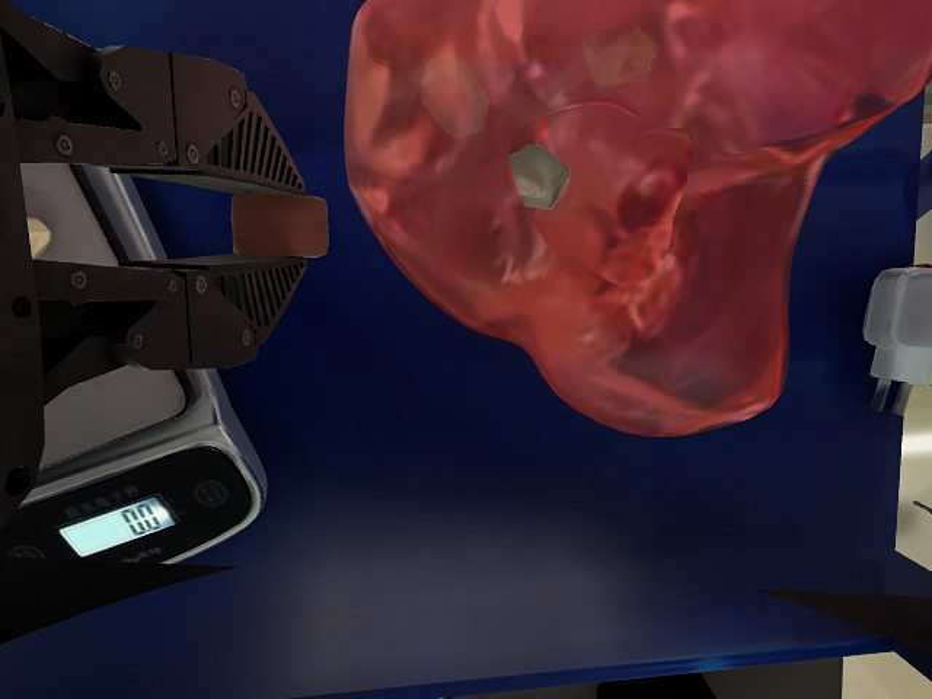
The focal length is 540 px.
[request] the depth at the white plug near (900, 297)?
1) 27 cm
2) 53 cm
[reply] 1) 27 cm
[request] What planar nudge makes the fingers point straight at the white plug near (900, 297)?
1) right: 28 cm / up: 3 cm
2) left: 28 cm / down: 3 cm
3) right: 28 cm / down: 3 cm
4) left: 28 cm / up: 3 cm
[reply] 3) right: 28 cm / down: 3 cm
